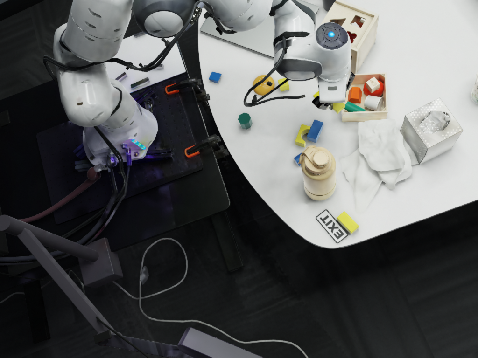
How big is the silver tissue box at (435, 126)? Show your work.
Real size ≈ 15.3 cm
Endpoints: (407, 143), (454, 116)
Size in the image = sqrt((454 - 407)^2 + (143 - 116)^2) = 54 px
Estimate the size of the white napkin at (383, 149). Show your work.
Real size ≈ 20.1 cm
Endpoints: (373, 119), (395, 185)
Size in the image = sqrt((395 - 373)^2 + (185 - 119)^2) = 70 px
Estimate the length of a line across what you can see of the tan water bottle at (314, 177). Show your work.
Real size ≈ 8.7 cm
Endpoints: (303, 179), (335, 174)
Size in the image = sqrt((335 - 303)^2 + (179 - 174)^2) = 32 px
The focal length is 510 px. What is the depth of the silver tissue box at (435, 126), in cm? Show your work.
Depth = focal length * real size / size in the image = 510 * 15.3 / 54 = 144.5 cm
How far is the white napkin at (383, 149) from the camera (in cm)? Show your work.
Depth = focal length * real size / size in the image = 510 * 20.1 / 70 = 146.4 cm
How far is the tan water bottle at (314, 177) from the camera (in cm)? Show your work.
Depth = focal length * real size / size in the image = 510 * 8.7 / 32 = 138.7 cm
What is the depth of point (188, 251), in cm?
224.0
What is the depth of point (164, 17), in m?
0.869
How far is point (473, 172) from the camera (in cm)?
144.5
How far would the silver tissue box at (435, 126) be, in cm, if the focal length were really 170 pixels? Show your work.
Depth = focal length * real size / size in the image = 170 * 15.3 / 54 = 48.2 cm
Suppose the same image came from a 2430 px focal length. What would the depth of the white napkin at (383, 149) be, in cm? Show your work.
Depth = focal length * real size / size in the image = 2430 * 20.1 / 70 = 697.8 cm
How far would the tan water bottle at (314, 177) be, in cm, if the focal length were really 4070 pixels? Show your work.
Depth = focal length * real size / size in the image = 4070 * 8.7 / 32 = 1106.5 cm
